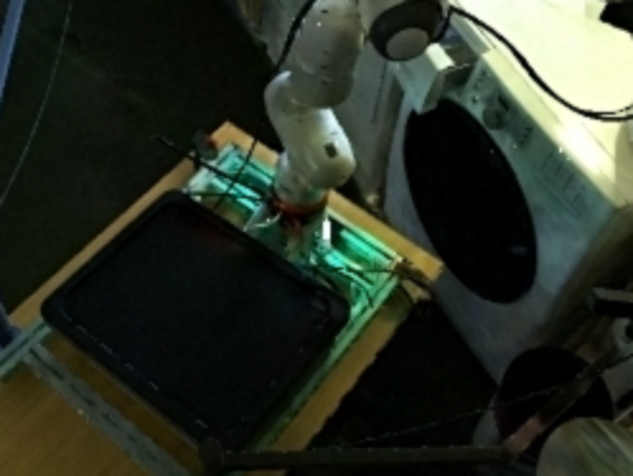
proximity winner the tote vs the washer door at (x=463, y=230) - the tote
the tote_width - 1.6 ft
